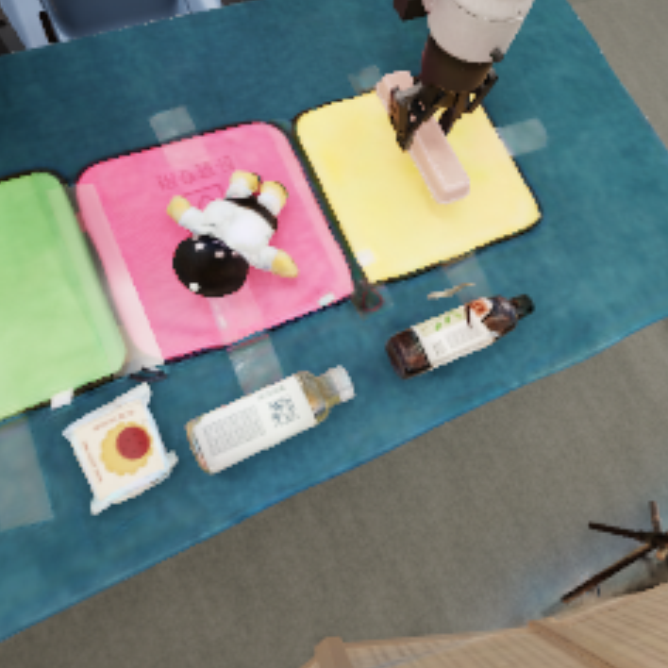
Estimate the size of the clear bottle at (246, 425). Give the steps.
Physical span ≈ 16.5 cm
Edge pixels: (192, 452), (333, 384)
Span in the image = sqrt((333 - 192)^2 + (452 - 384)^2) = 157 px
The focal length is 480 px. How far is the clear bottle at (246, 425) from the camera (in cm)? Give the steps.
Depth = focal length * physical span / span in the image = 480 * 16.5 / 157 = 50.4 cm
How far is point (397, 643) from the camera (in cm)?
110.3
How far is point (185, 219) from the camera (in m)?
0.590
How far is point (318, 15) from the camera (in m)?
0.755
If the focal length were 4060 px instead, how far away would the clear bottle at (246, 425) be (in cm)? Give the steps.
Depth = focal length * physical span / span in the image = 4060 * 16.5 / 157 = 426.7 cm
